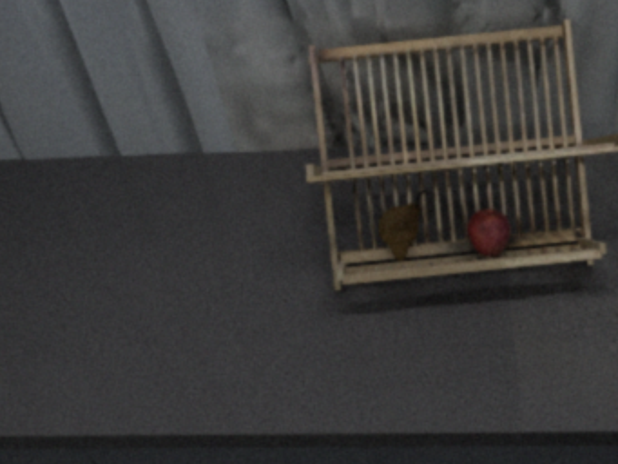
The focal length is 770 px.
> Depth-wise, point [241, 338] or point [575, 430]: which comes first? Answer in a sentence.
Point [575, 430] is closer.
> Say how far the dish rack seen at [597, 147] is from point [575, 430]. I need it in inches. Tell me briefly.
Estimated: 15.3 inches.
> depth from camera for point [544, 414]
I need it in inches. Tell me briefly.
Estimated at 41.3 inches.
